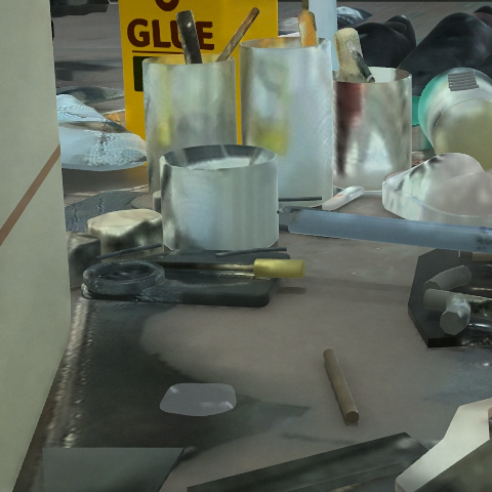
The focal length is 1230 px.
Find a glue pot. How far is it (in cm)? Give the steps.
Location: (179, 112)
Opposite edges: (143, 91), (236, 106)
Apparent size = sqrt((236 - 143)^2 + (106 - 91)^2) = 94 px
Actual size ≈ 7.6 cm
Depth = focal length * actual size / apparent size = 1230 * 7.6 / 94 = 99.4 cm
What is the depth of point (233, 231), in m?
0.849
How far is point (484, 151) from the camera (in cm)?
102.4
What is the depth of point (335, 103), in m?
1.009
